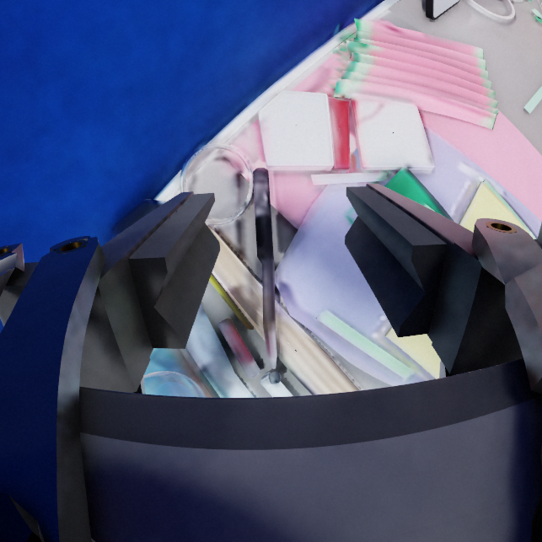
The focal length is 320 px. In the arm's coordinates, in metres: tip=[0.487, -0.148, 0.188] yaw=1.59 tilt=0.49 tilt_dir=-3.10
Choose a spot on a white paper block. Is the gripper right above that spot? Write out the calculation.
White paper block: at (295, 114)
Going straight down, the gripper lands at: (281, 249)
Error right in the picture ≈ 0.016 m
Error up in the picture ≈ 0.097 m
Picture right, in the arm's axes = (cos(yaw), sin(yaw)) = (cos(1.59), sin(1.59)) = (-0.019, 1.000)
Picture up, in the arm's axes = (-sin(yaw), cos(yaw)) = (-1.000, -0.019)
Move = error right * picture right + error up * picture up = 0.016 * (-0.019, 1.000) + 0.097 * (-1.000, -0.019) = (-0.097, 0.014) m
Goal = tip + move = (0.487, -0.148) + (-0.097, 0.014) = (0.390, -0.134) m
Length of the move = sqrt((-0.097)^2 + 0.014^2) = 0.098 m
Lined up (within 0.02 m)? 0.098 >= 0.02, so no
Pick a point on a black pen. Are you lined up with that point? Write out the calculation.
Black pen: at (266, 227)
Going straight down, the gripper lands at: (281, 249)
Error right in the picture ≈ -0.009 m
Error up in the picture ≈ 0.013 m
Picture right, in the arm's axes = (cos(yaw), sin(yaw)) = (cos(1.59), sin(1.59)) = (-0.019, 1.000)
Picture up, in the arm's axes = (-sin(yaw), cos(yaw)) = (-1.000, -0.019)
Move = error right * picture right + error up * picture up = -0.009 * (-0.019, 1.000) + 0.013 * (-1.000, -0.019) = (-0.013, -0.009) m
Goal = tip + move = (0.487, -0.148) + (-0.013, -0.009) = (0.474, -0.157) m
Length of the move = sqrt((-0.013)^2 + (-0.009)^2) = 0.016 m
Lined up (within 0.02 m)? 0.016 < 0.02, so yes
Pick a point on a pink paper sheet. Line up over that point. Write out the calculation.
Pink paper sheet: at (514, 156)
Going straight down, the gripper lands at: (281, 249)
Error right in the picture ≈ 0.216 m
Error up in the picture ≈ 0.074 m
Picture right, in the arm's axes = (cos(yaw), sin(yaw)) = (cos(1.59), sin(1.59)) = (-0.019, 1.000)
Picture up, in the arm's axes = (-sin(yaw), cos(yaw)) = (-1.000, -0.019)
Move = error right * picture right + error up * picture up = 0.216 * (-0.019, 1.000) + 0.074 * (-1.000, -0.019) = (-0.078, 0.215) m
Goal = tip + move = (0.487, -0.148) + (-0.078, 0.215) = (0.409, 0.067) m
Length of the move = sqrt((-0.078)^2 + 0.215^2) = 0.229 m
Lined up before moving (within 0.02 m)? 0.229 >= 0.02, so no
